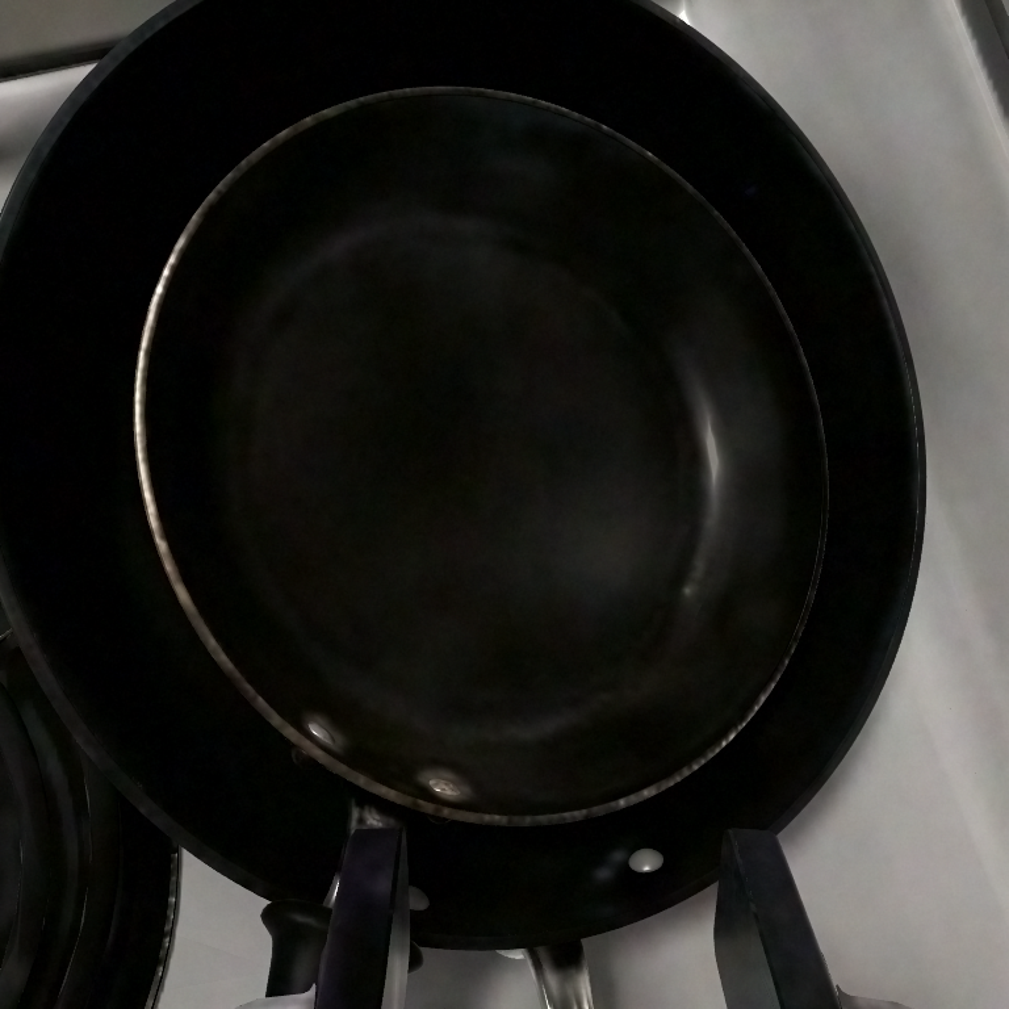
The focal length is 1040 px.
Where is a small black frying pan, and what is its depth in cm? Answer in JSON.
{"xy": [474, 326], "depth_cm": 31.8}
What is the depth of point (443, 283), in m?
0.317
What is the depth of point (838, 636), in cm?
32.9
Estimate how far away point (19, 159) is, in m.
0.293
